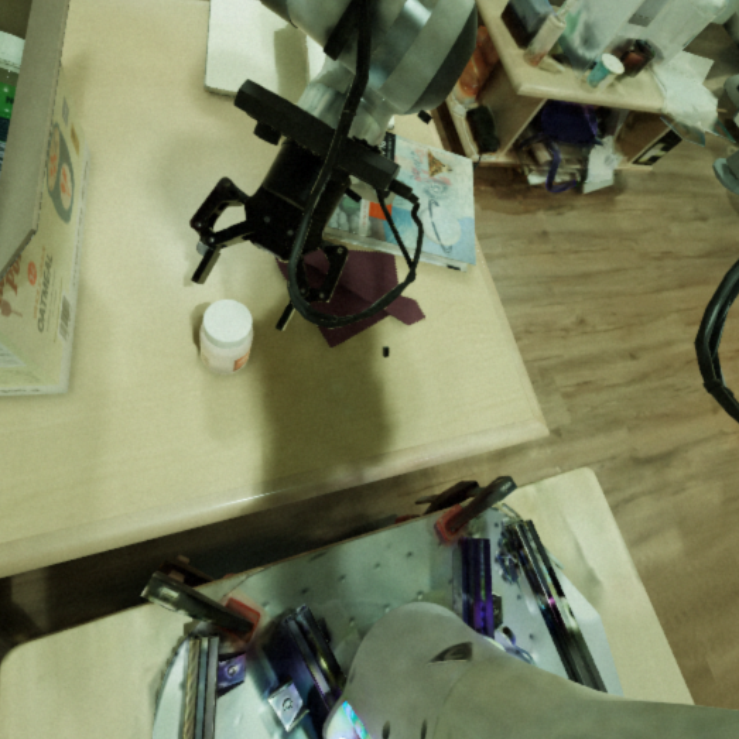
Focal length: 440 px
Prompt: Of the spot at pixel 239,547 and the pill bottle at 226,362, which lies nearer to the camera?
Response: the pill bottle at 226,362

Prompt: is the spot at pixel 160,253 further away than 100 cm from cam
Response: no

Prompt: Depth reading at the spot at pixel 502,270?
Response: ~170.8 cm

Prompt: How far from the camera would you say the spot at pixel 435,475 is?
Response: ~135.4 cm

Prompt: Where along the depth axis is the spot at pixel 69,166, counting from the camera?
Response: ~42.7 cm

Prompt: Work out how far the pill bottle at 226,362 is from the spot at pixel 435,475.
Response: ~102.6 cm

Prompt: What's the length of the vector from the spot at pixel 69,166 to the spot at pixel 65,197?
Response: ~3.9 cm

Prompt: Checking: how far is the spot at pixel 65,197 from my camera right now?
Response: ~41.5 cm

